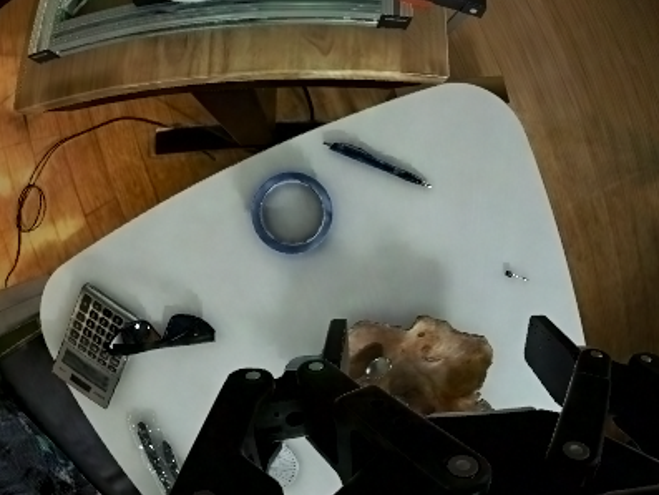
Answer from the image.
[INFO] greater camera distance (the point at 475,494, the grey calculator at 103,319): the grey calculator at 103,319
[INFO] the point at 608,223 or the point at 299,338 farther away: the point at 608,223
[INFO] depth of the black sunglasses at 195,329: 470 millimeters
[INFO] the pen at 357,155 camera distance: 455 millimeters
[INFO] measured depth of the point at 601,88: 1204 millimeters
